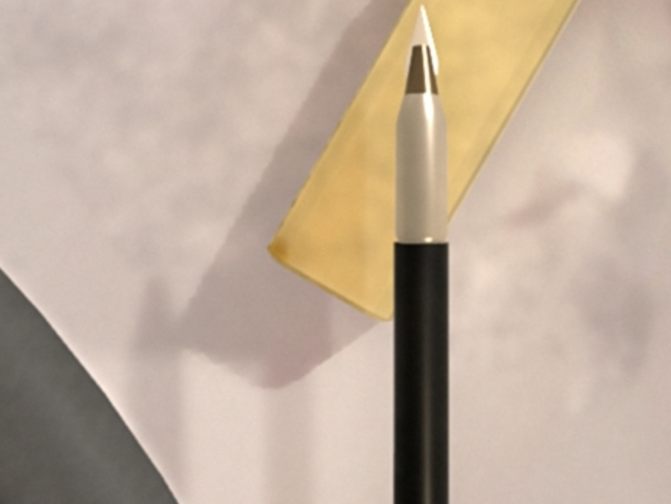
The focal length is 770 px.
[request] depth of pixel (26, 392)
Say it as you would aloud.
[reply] twenty-five centimetres
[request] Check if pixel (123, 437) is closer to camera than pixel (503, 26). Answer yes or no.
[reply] no
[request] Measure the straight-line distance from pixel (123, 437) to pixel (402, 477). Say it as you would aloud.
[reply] sixteen centimetres
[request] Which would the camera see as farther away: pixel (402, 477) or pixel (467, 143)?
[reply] pixel (467, 143)
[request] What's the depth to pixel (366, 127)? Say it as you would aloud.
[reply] fourteen centimetres
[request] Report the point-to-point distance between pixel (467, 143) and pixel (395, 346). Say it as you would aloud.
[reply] four centimetres
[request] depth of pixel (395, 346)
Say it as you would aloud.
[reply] eleven centimetres
